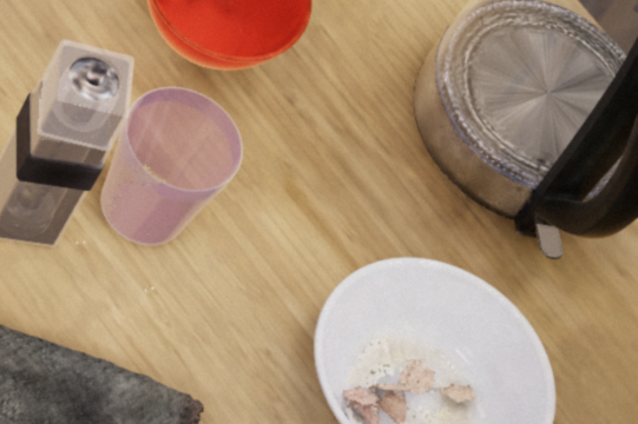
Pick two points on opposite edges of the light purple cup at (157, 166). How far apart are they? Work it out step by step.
Real size ≈ 10.0 cm
Edges: (106, 218), (219, 105)
Apparent size = sqrt((219 - 106)^2 + (218 - 105)^2) = 160 px
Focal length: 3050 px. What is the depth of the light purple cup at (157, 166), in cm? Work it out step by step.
Distance from the camera = focal length * real size / apparent size = 3050 * 10.0 / 160 = 190.6 cm
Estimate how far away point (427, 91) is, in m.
2.00
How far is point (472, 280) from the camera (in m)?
1.90
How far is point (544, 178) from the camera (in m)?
1.96
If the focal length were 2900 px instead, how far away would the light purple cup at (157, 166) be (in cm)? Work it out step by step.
Distance from the camera = focal length * real size / apparent size = 2900 * 10.0 / 160 = 181.2 cm
